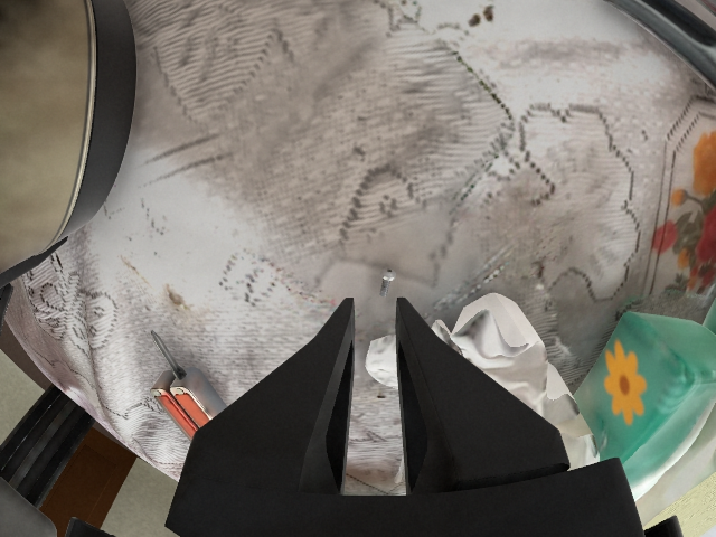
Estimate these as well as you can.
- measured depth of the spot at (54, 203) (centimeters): 8.0
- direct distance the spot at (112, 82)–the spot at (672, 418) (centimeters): 26.6
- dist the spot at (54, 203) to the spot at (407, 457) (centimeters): 14.5
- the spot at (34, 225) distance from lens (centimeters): 7.5
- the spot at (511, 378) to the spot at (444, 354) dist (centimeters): 7.1
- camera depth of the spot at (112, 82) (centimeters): 8.2
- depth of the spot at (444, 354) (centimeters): 7.0
